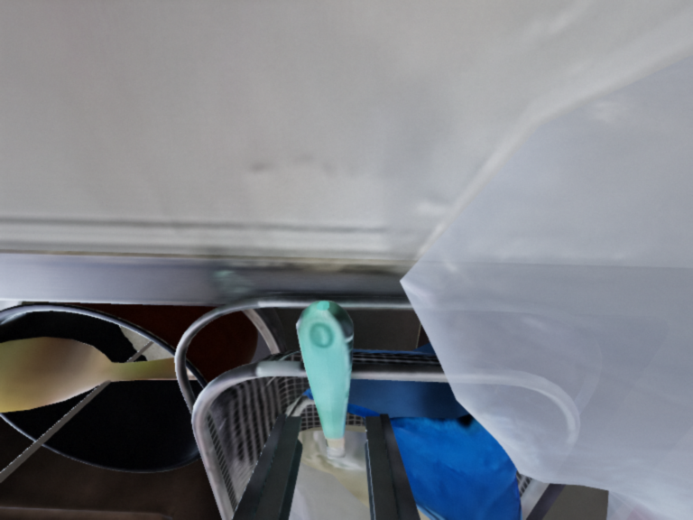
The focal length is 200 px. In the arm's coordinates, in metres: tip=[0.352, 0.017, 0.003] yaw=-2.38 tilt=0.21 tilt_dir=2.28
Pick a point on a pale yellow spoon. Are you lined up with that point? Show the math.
Pale yellow spoon: at (41, 381)
Spot straight below the gripper: (334, 422)
Offset right in the picture ≈ -0.289 m
Offset up in the picture ≈ -0.058 m (measured parallel to the ground, though from here the point appears above the landing spot)
Picture right, in the arm's axes = (cos(yaw), sin(yaw)) = (cos(-2.38), sin(-2.38)) = (-0.724, -0.690)
Picture up, in the arm's axes = (-sin(yaw), cos(yaw)) = (0.690, -0.724)
Move = offset right × picture right + offset up × picture up = -0.289 × (-0.724, -0.690) + (-0.058) × (0.690, -0.724) = (0.169, 0.241) m
Target = tip + move = (0.352, 0.017) + (0.169, 0.241) = (0.521, 0.258) m
Distance to move = √(0.169² + 0.241²) = 0.294 m
Lined up (within 0.02 m)? 0.294 ≥ 0.02, so no
